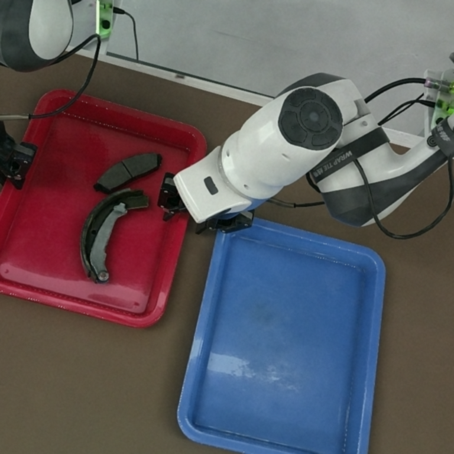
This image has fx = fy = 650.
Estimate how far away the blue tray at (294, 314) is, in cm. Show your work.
Physical size ≈ 26.2 cm
Opposite edges: (196, 323), (376, 363)
Size in the image = √((376 − 196)² + (363 − 323)²) = 184 px
Depth = focal length × physical size / size in the image = 650 × 26.2 / 184 = 92.6 cm
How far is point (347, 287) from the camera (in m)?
1.000
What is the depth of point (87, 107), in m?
1.011
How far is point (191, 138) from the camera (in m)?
1.023
